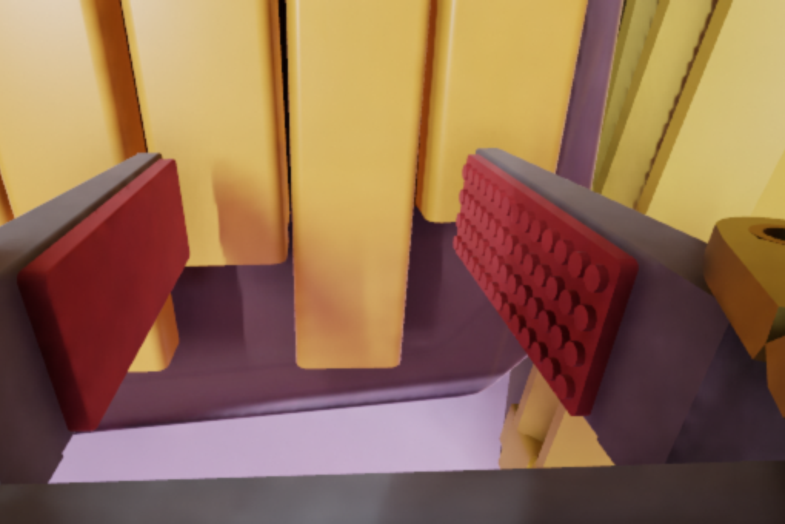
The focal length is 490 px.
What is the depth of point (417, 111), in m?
0.116
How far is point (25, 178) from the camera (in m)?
0.121
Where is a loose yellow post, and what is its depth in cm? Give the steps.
Pixel: (339, 111)
Opposite edges: (291, 184), (415, 184)
Size in pixels = 415 - 291 = 124 px
Real size ≈ 3.2 cm
Distance from the camera = focal length × real size / size in pixels = 490 × 3.2 / 124 = 12.6 cm
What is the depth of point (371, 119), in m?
0.116
